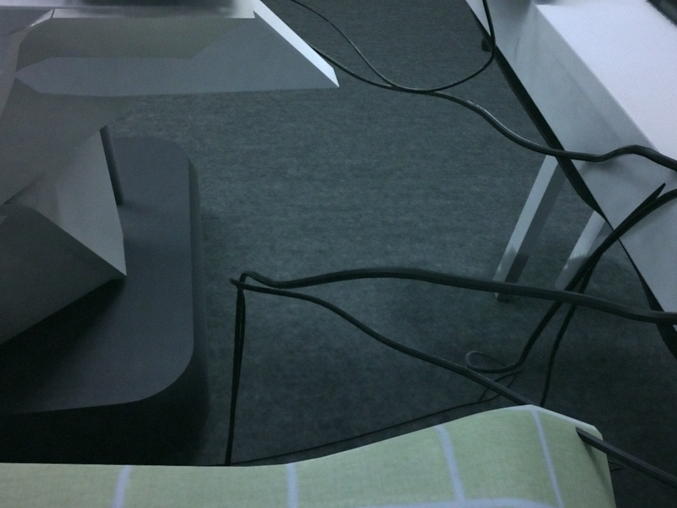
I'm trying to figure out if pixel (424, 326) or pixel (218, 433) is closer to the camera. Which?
The closer one is pixel (218, 433).
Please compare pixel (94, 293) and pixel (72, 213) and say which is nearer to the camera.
Going with pixel (72, 213).
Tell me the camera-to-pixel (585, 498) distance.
Its depth is about 187 millimeters.
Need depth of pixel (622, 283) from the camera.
Roughly 1317 millimeters.
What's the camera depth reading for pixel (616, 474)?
Its depth is about 963 millimeters.
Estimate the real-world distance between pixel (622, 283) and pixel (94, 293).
About 1115 millimeters.
